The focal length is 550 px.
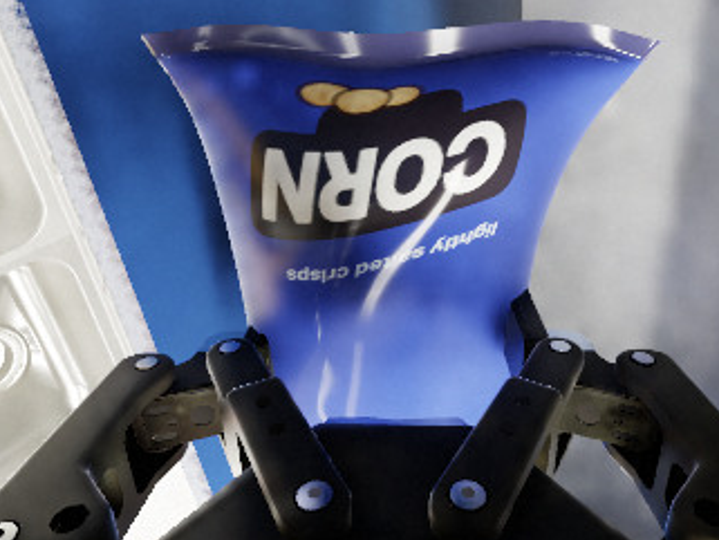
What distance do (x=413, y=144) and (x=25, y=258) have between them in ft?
2.694

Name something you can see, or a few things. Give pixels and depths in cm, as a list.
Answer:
- blue snack bag (413, 142): 12.4 cm

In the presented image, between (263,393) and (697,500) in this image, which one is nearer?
(697,500)

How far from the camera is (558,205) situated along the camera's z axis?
442mm

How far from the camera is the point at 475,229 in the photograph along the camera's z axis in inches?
5.16

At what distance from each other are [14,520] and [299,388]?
0.071m

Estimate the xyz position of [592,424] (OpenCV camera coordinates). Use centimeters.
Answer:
(5.7, 3.8, 13.2)

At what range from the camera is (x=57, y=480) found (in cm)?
10.5

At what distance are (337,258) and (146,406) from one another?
0.056 meters

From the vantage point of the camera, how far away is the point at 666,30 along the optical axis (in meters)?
0.334

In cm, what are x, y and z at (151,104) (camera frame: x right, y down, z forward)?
(-6.7, -5.4, 18.4)

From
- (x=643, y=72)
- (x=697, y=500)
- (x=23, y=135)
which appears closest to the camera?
(x=697, y=500)

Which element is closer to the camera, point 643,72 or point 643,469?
point 643,469

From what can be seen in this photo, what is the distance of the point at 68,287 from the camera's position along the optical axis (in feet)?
2.924

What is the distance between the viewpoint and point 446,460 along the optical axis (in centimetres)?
10.6

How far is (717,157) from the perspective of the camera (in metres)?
0.352

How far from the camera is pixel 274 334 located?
147mm

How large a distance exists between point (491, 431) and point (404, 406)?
0.227 feet
